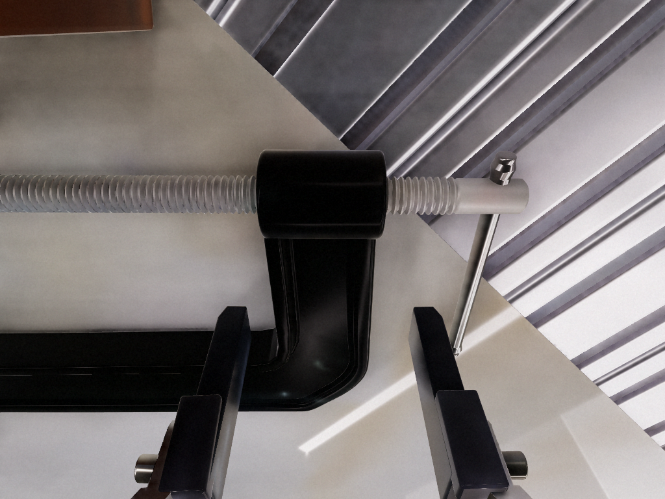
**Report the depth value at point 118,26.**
4.0 inches from the camera.

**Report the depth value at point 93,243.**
6.4 inches from the camera.

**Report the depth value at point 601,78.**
5.2 inches from the camera.

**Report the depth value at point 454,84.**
5.2 inches from the camera.

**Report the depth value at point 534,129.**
5.6 inches from the camera.

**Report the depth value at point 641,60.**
5.1 inches from the camera.

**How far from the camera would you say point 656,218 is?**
It's about 6.2 inches away.

